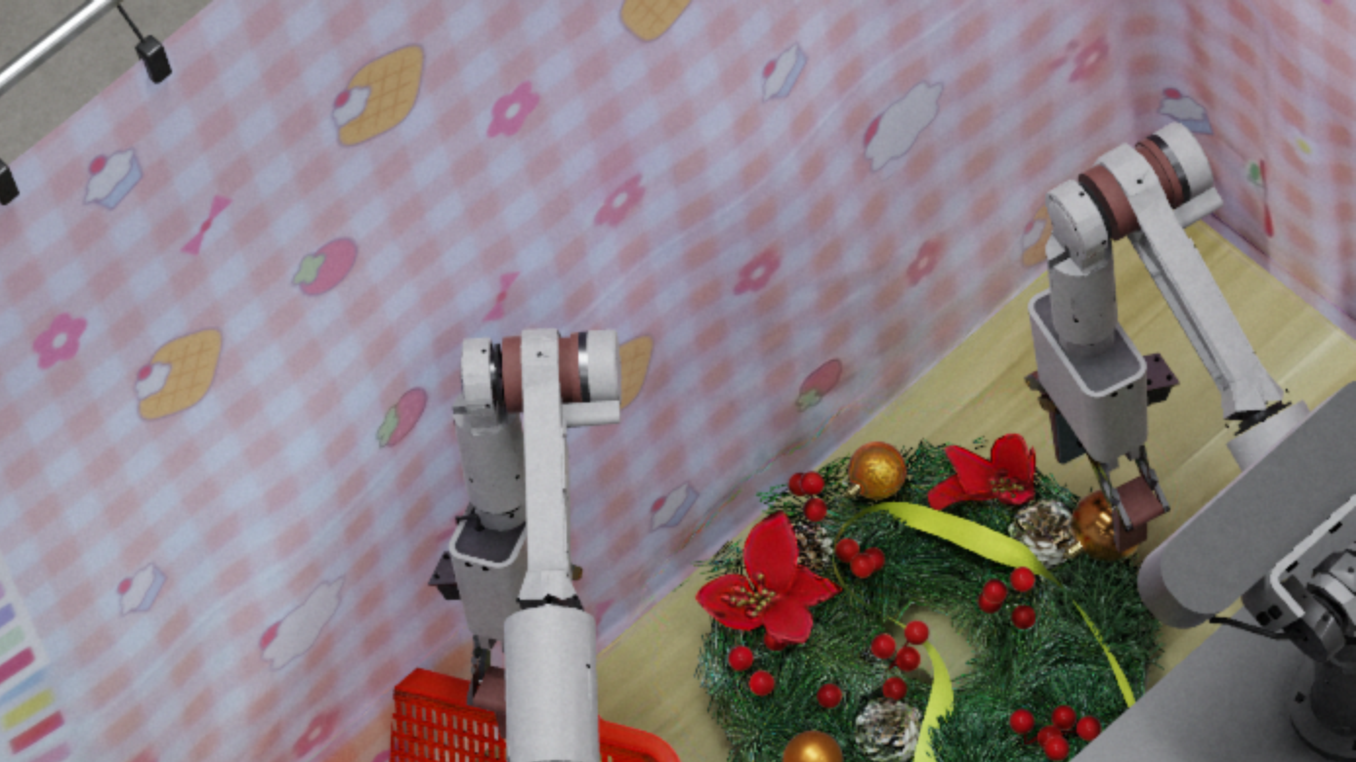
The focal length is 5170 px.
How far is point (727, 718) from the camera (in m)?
3.382
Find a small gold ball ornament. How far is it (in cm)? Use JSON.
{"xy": [807, 751], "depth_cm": 331.8}
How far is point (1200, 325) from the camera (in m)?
3.066
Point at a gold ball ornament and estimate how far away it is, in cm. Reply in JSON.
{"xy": [882, 469], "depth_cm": 339.3}
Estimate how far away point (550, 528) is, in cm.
300.9
